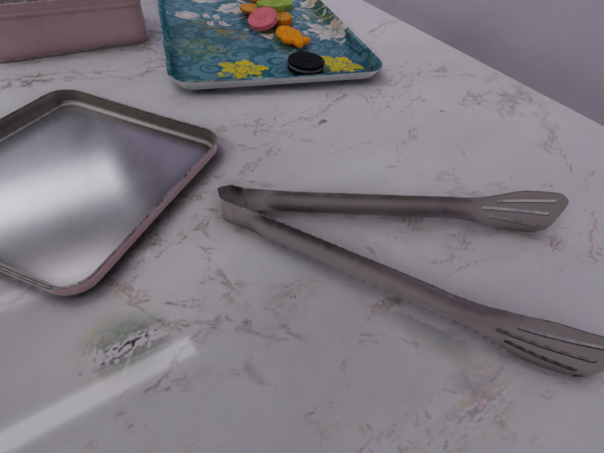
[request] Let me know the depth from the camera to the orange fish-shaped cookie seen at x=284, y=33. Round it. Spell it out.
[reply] forty-eight centimetres
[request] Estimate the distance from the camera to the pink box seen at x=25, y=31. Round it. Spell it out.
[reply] thirty-nine centimetres
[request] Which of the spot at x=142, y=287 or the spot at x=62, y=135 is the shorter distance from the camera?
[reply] the spot at x=142, y=287
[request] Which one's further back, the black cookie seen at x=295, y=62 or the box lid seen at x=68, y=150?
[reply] the black cookie
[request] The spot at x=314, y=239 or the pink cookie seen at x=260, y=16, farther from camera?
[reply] the pink cookie seen at x=260, y=16
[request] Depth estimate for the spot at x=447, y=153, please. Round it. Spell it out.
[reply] thirty-six centimetres
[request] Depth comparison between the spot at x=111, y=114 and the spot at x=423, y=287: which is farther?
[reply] the spot at x=111, y=114
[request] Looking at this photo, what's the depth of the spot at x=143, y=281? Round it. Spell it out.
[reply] twenty-three centimetres
